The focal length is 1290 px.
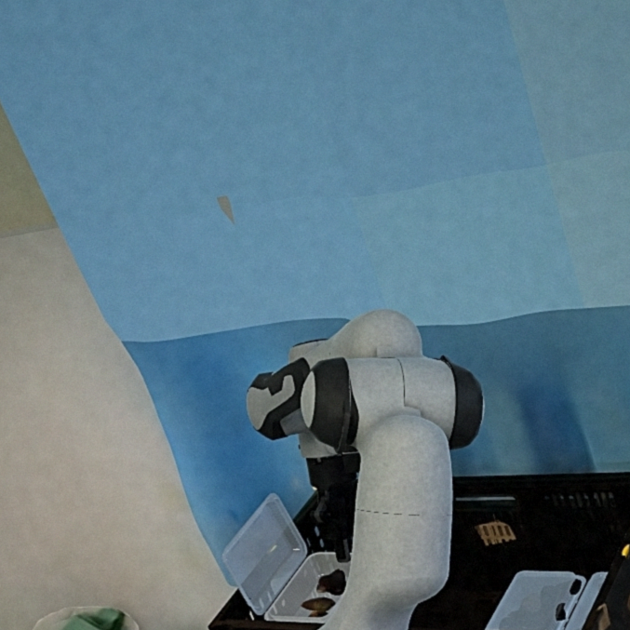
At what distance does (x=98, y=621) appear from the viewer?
279.1 cm

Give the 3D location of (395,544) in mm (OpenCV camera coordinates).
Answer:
(87, 251, 1396)

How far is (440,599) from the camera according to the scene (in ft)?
6.997

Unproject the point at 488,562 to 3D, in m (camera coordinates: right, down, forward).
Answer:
(0.284, 0.405, 2.090)

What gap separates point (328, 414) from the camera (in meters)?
1.478

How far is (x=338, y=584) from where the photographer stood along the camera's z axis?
1981mm

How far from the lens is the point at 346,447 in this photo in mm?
1963

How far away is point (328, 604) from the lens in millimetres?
1952

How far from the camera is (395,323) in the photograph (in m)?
1.587

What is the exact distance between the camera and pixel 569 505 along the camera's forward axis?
195.9cm

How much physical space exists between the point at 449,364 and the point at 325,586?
0.591 metres

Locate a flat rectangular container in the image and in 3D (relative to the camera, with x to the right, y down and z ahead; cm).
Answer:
[536, 596], at (34.3, 43.5, 197.0)

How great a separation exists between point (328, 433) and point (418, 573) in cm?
19.9
